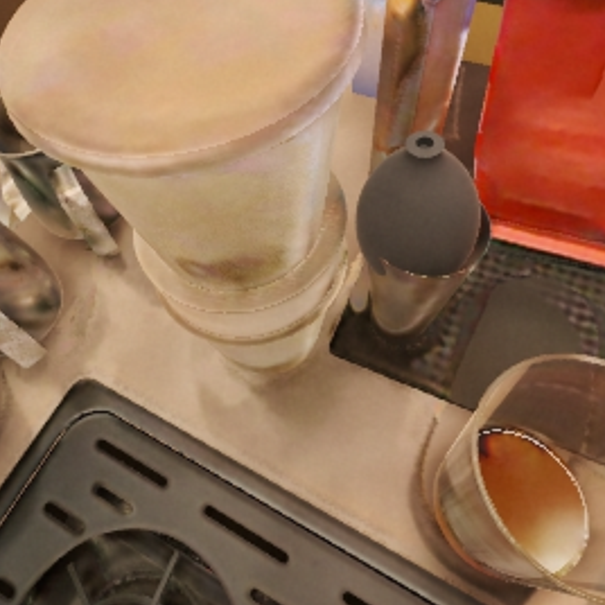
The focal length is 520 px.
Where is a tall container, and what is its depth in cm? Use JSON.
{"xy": [181, 93], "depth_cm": 10.8}
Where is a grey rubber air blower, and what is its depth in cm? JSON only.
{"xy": [432, 190], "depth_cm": 17.9}
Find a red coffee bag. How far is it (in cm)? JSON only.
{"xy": [567, 163], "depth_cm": 25.1}
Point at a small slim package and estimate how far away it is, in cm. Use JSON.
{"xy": [423, 77], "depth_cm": 24.6}
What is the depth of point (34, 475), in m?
0.265
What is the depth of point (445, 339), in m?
0.274
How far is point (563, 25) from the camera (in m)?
0.208
